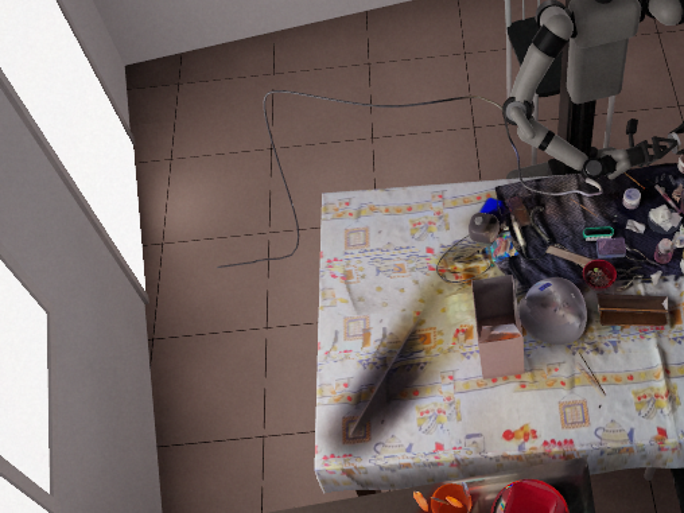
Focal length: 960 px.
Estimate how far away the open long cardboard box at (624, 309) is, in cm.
285.3
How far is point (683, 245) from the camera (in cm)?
280.4
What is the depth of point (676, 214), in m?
2.954
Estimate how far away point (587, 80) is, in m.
3.016
